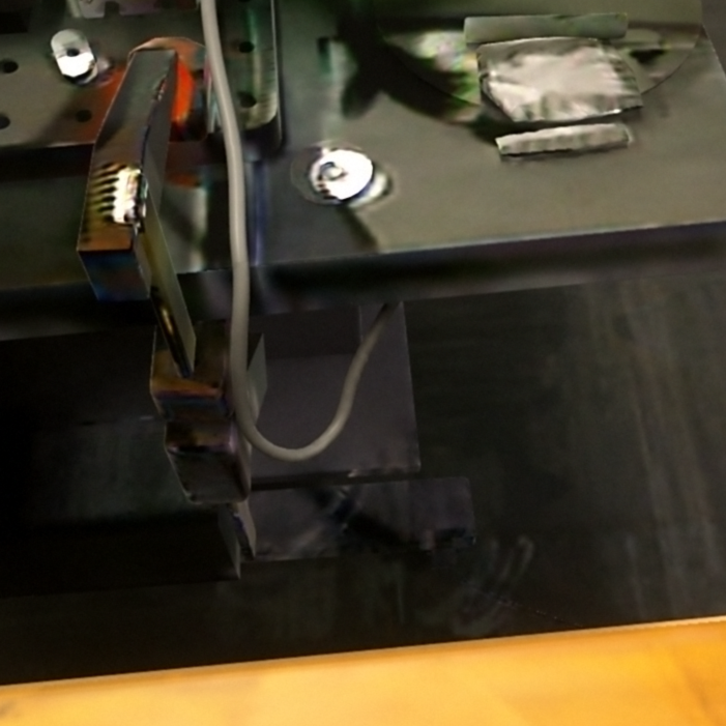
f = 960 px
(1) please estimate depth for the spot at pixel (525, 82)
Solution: Looks like 30 centimeters.
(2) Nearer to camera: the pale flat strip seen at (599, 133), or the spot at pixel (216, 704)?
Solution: The spot at pixel (216, 704) is the nearer one.
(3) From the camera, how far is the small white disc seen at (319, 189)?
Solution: Somewhere near 29 centimeters.
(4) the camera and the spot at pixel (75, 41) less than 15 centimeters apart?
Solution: no
